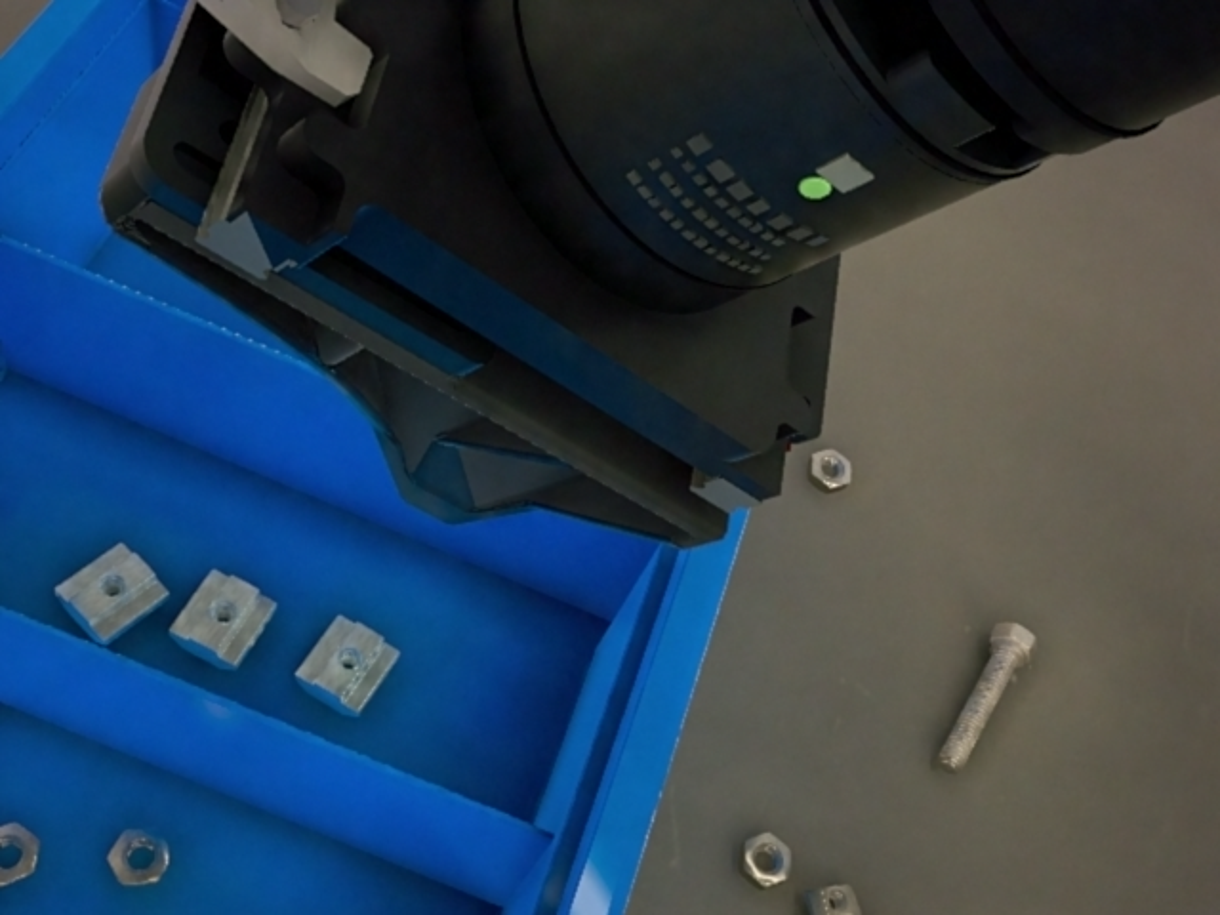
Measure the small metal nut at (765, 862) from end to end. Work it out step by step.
Real size ~ 1.3 cm
Opposite edges: (745, 842), (783, 880)
Size in pixels = sqrt((783 - 745)**2 + (880 - 842)**2) = 54 px
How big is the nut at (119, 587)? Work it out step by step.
Real size ~ 2.1 cm
Opposite edges: (76, 620), (148, 566)
Size in pixels = sqrt((148 - 76)**2 + (620 - 566)**2) = 90 px
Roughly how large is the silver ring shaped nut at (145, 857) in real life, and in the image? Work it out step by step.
Real size ~ 1.4 cm
Opposite edges: (109, 857), (173, 857)
Size in pixels = 173 - 109 = 64 px
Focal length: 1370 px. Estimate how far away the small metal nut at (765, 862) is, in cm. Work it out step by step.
Distance = focal length * real size / size in pixels = 1370 * 1.3 / 54 = 33.0 cm
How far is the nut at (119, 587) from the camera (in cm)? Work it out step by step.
Distance = focal length * real size / size in pixels = 1370 * 2.1 / 90 = 32.0 cm
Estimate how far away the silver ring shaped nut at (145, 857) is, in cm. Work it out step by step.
Distance = focal length * real size / size in pixels = 1370 * 1.4 / 64 = 30.0 cm
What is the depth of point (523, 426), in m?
0.187
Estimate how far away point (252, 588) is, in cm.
34.4
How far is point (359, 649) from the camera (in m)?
0.343
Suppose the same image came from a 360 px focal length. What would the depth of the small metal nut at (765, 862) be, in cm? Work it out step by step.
Distance = focal length * real size / size in pixels = 360 * 1.3 / 54 = 8.7 cm
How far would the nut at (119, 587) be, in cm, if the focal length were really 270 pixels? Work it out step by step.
Distance = focal length * real size / size in pixels = 270 * 2.1 / 90 = 6.3 cm
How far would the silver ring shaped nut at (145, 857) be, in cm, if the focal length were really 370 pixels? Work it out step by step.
Distance = focal length * real size / size in pixels = 370 * 1.4 / 64 = 8.1 cm
